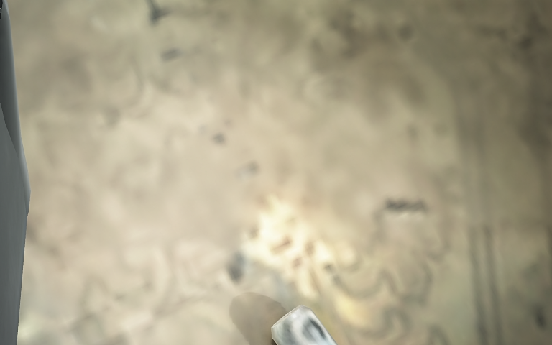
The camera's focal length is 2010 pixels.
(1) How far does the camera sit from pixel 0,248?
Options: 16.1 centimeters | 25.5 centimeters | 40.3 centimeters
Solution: 40.3 centimeters
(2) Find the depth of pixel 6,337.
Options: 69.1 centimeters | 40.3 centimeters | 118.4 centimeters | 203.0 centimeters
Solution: 40.3 centimeters
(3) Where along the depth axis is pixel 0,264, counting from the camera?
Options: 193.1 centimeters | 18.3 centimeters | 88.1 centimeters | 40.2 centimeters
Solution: 40.2 centimeters
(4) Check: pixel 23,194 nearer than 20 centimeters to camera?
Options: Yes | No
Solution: No
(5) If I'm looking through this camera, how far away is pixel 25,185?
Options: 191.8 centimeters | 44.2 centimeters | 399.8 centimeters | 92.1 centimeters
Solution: 44.2 centimeters
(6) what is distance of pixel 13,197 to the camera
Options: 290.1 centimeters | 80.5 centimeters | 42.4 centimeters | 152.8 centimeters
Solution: 42.4 centimeters
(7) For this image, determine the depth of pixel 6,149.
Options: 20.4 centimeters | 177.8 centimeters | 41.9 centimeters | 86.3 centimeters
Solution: 41.9 centimeters
